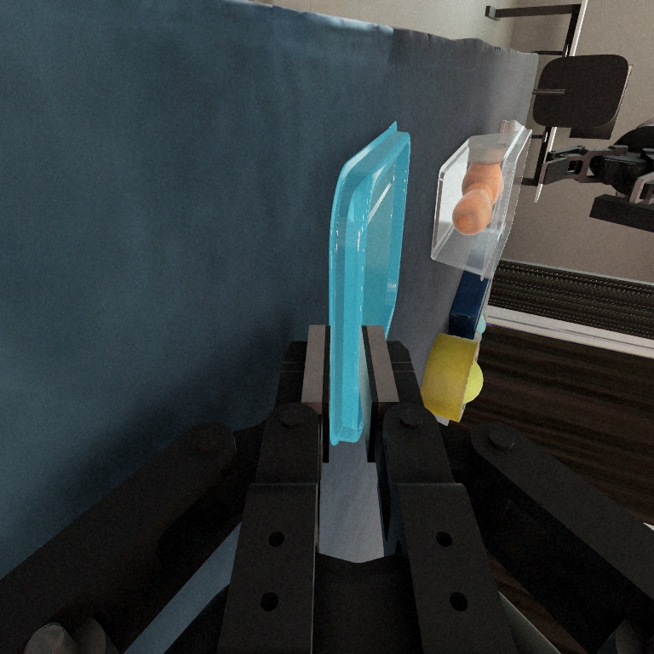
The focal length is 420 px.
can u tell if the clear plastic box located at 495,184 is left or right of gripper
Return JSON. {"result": "right"}
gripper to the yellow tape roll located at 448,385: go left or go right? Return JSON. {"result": "right"}
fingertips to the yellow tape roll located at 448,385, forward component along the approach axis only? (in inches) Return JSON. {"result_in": 10.6}
